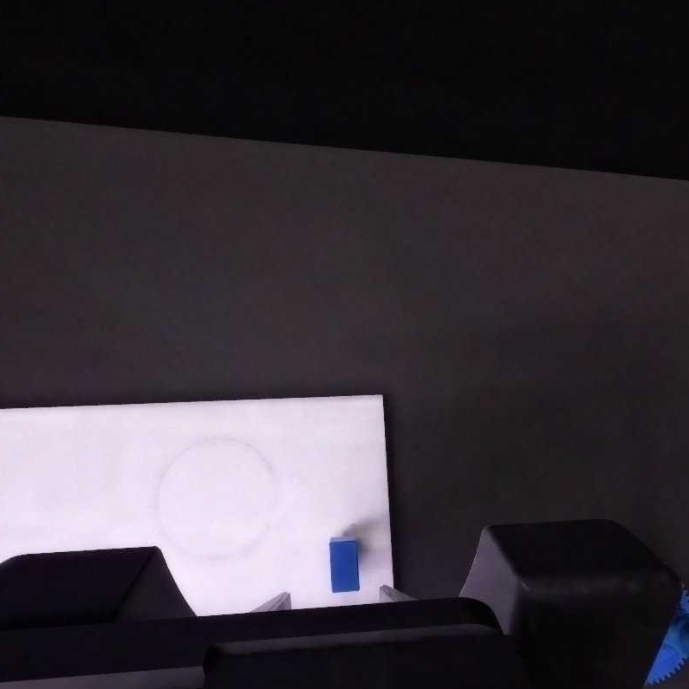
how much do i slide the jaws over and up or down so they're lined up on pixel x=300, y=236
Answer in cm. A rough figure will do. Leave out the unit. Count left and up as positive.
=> 2, 13
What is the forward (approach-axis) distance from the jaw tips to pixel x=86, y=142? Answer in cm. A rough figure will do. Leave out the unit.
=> 20
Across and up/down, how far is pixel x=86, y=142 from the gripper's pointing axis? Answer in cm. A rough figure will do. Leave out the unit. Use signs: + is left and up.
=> 15, 18
